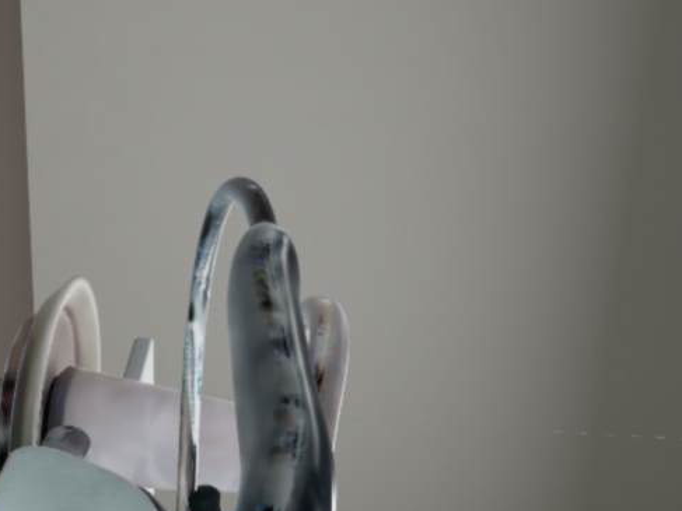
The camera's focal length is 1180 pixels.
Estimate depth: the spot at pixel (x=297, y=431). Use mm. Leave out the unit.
171
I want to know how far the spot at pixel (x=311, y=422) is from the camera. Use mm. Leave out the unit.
176
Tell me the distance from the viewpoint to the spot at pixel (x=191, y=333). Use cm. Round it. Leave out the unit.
35
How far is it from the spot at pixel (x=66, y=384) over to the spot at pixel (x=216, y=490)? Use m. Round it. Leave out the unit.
0.18
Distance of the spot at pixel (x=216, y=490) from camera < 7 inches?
No
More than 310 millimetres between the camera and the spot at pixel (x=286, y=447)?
No
